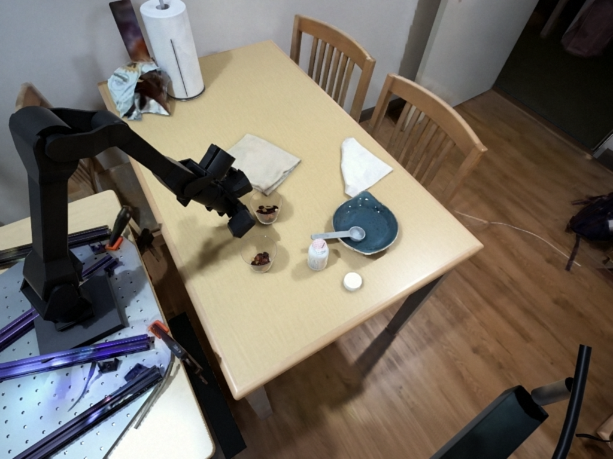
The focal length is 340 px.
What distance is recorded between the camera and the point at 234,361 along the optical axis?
738mm

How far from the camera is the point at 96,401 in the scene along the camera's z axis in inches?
23.44

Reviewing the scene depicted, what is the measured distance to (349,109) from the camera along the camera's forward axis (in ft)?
7.455

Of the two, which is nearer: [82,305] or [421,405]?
[82,305]

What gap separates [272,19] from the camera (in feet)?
5.110

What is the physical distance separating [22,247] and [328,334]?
70.6 cm

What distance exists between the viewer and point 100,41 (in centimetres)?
128.4

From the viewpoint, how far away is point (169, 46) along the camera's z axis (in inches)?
42.93

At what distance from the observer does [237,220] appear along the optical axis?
78.3cm

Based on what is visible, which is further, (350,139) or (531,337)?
(531,337)

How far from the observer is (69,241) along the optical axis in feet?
2.458

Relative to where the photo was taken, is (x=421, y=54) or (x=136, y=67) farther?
(x=421, y=54)

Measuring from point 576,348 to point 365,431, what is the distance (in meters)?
1.073

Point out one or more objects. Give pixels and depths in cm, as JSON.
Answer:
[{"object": "snack bag", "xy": [149, 100], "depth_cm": 124.4}, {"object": "wooden dining chair", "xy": [411, 90], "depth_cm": 119.9}, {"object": "paper towel roll", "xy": [158, 22], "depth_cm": 103.1}, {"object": "clear cup", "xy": [255, 201], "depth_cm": 94.1}, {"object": "grey spoon", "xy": [360, 235], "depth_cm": 92.3}, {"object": "blue bowl", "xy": [381, 233], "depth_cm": 93.3}]

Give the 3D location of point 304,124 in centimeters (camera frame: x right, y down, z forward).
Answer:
(-0.8, -38.0, 120.9)

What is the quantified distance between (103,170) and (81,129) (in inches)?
43.39

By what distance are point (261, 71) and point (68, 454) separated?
52.72 inches

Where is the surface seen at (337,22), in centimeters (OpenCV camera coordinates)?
(16.0, -107.5, 174.0)
